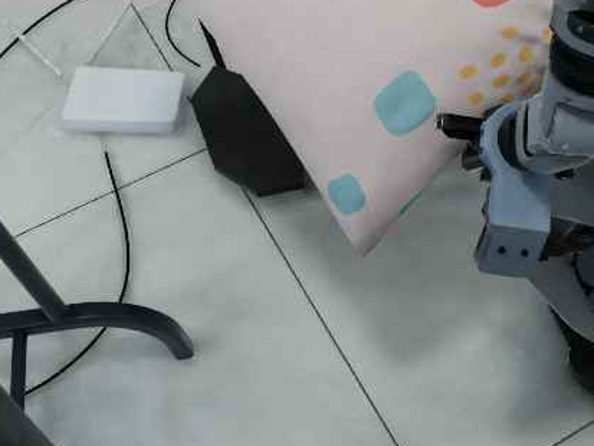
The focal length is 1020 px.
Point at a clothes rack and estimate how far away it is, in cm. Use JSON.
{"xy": [38, 288], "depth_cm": 108.1}
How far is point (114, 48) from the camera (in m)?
1.55
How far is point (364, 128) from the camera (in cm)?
88.1
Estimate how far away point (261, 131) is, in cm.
140.7
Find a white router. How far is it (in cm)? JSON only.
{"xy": [120, 105], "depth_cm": 145.0}
